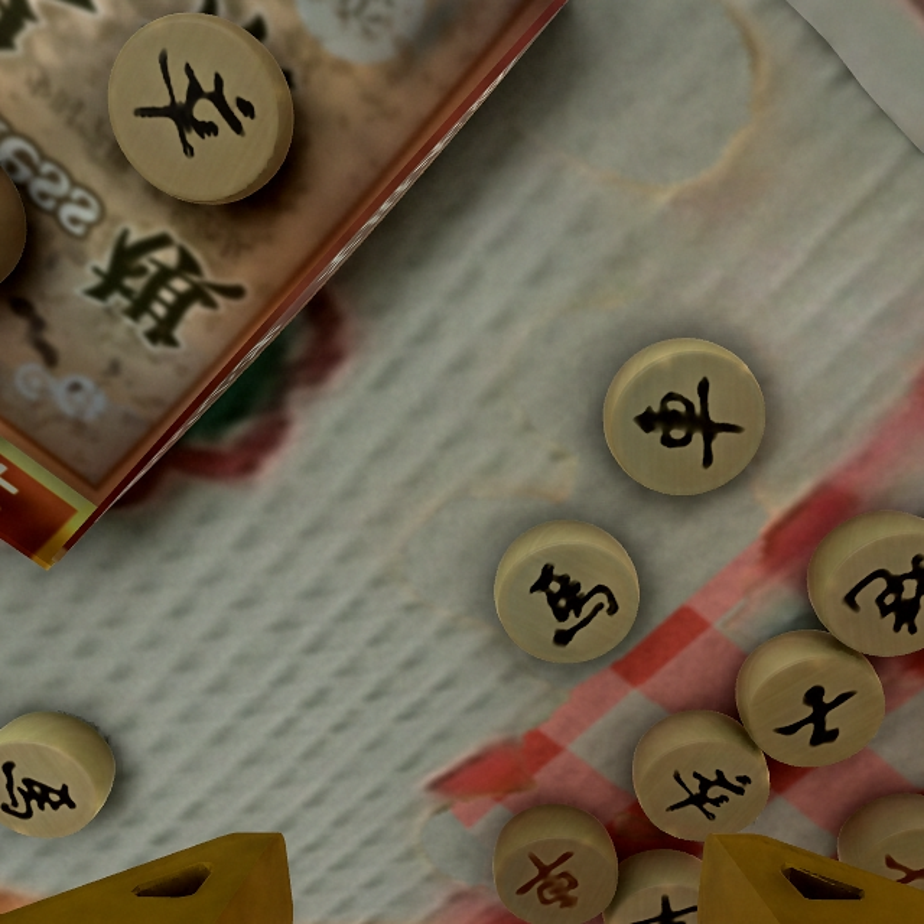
Question: Is the red chariot at 543,856 within 30 millimeters of the gripper's line of approach?
Answer: Nope

Question: Estimate the straight-line distance from the gripper tips to point 573,113. In millimeters, please. Number only.
Answer: 109

Question: hmm, the black soldier at 677,784... left of my hand or right?
Answer: right

